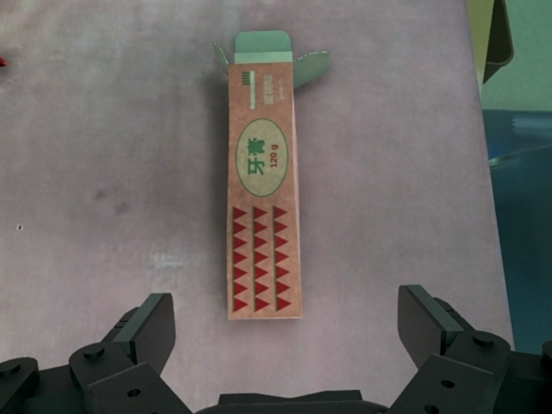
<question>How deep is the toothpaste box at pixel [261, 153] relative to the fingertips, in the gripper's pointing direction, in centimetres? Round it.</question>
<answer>About 11cm.</answer>
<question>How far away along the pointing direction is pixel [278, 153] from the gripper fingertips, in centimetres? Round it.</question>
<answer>About 11cm.</answer>
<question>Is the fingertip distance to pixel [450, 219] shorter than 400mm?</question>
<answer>Yes.</answer>
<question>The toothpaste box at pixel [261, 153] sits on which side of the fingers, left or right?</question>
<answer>Left.</answer>
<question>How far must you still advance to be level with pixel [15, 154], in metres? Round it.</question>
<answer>About 0.15m.</answer>
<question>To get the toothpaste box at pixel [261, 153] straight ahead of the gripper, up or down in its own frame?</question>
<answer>Up.</answer>
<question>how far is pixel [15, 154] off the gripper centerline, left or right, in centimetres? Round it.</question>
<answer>20cm left.</answer>
